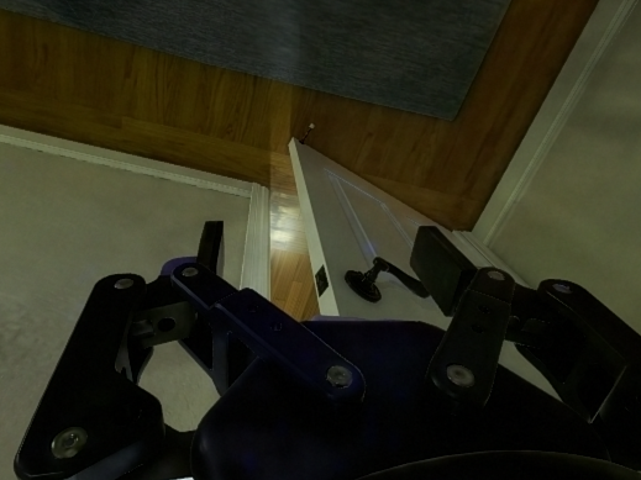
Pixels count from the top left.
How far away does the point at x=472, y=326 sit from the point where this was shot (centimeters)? roughly 9.5 cm
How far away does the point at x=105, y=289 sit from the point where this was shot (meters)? roughly 0.094 m
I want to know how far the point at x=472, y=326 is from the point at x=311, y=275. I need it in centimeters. roughly 156.6 cm
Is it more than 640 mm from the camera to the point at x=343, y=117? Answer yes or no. yes
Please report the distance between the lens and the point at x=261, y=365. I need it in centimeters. roughly 8.3 cm
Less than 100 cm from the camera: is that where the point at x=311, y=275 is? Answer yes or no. no
